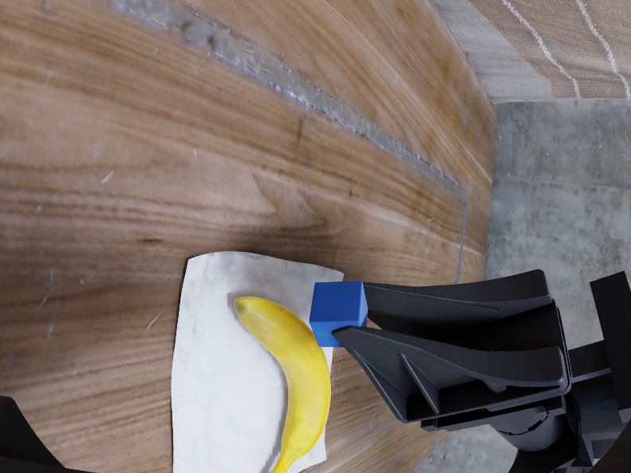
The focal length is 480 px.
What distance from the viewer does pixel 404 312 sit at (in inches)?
10.50

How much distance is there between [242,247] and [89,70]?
0.536 feet

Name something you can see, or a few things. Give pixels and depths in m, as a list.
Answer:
- blue block (350,305): 0.239 m
- yellow toy banana (305,405): 0.367 m

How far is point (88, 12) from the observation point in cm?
21.2

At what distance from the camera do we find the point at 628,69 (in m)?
0.727

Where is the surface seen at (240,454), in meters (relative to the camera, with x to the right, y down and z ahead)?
(-0.060, 0.167, 0.339)

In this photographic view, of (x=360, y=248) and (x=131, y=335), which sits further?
(x=360, y=248)

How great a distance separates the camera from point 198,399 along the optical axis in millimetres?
300

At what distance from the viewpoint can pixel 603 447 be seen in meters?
0.274

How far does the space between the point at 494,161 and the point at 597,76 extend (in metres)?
0.328

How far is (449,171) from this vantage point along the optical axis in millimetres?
743

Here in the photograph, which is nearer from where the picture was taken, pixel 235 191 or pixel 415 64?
pixel 235 191

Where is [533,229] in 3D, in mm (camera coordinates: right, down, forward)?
(482, -23, 986)

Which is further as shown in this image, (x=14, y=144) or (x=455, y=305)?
(x=455, y=305)

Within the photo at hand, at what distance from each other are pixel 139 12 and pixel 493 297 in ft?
0.849

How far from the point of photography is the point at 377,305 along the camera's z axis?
0.263 meters

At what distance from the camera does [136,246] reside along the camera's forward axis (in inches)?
10.06

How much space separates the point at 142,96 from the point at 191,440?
0.727 ft
